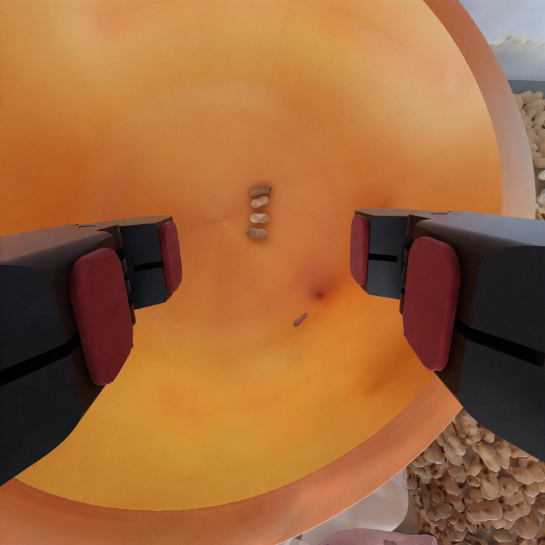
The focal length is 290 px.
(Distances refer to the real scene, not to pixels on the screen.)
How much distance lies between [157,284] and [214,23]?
0.342 m

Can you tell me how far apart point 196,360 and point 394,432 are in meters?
0.239

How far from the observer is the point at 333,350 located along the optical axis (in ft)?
0.907

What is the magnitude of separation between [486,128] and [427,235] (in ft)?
0.723

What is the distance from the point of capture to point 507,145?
21.8 cm

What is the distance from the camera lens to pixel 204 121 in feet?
1.332

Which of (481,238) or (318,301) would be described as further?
(318,301)

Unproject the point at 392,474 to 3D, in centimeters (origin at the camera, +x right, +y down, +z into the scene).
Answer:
(7.2, 12.2, 17.3)

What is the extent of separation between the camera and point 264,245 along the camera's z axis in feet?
1.291

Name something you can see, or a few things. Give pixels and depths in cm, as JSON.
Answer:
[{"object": "peanut", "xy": [485, 452], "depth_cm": 32.8}]

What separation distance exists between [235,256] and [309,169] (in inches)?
6.40

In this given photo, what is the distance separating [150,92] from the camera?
0.370 metres

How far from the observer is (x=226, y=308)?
38.4 centimetres

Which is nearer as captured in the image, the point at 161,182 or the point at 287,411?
the point at 287,411

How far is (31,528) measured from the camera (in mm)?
141

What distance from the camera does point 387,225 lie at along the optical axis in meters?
0.126

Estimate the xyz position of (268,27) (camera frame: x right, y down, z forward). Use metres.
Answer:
(-0.004, -0.275, 0.321)

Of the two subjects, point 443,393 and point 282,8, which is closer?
point 443,393
